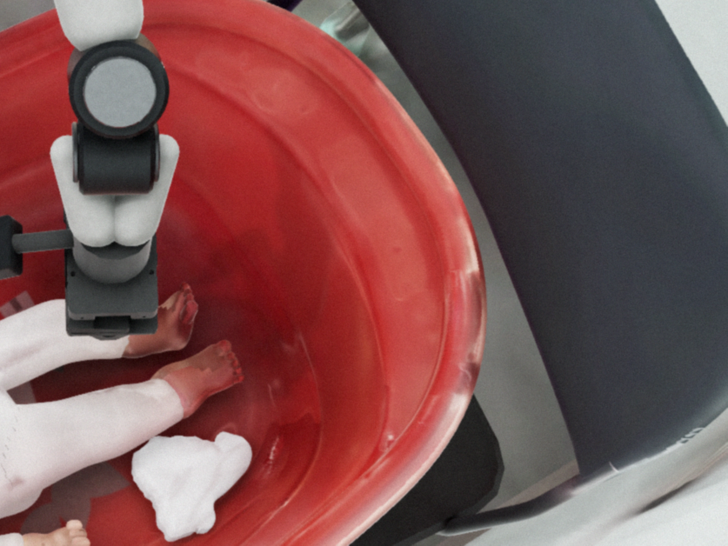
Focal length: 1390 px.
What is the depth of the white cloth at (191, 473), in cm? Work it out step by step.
Physical span ≈ 7.7 cm
Edges: (190, 436), (195, 531)
Span in pixels = √((195 - 190)² + (531 - 436)²) = 95 px
Distance from the camera = focal length · physical span / span in pixels = 1390 · 7.7 / 95 = 112.7 cm
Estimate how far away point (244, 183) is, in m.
1.128
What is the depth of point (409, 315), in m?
1.004
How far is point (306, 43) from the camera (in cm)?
104.9
